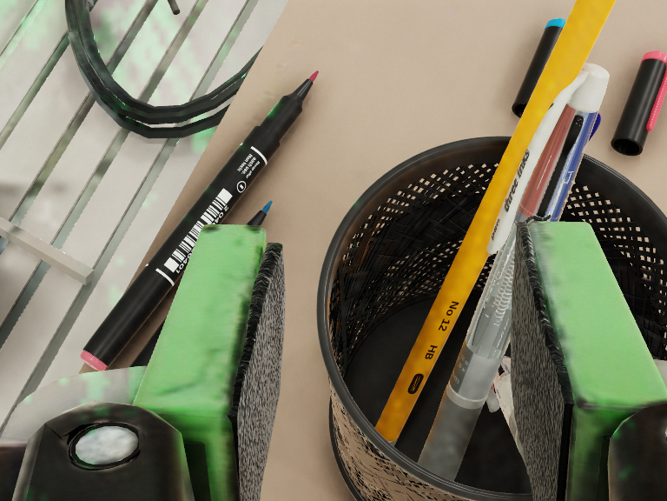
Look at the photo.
Q: please estimate depth for the black pen at pixel (98, 344)
Reply in plain English.
A: About 29.5 cm.
Q: At what distance from the camera does the multicolor pen at pixel (540, 164) appear? Reply in plain English.
A: Depth: 21.2 cm.
Q: How far into the scene is the yellow pencil at pixel (564, 70), counting from the camera? Reply in plain English.
A: Maybe 19.8 cm.
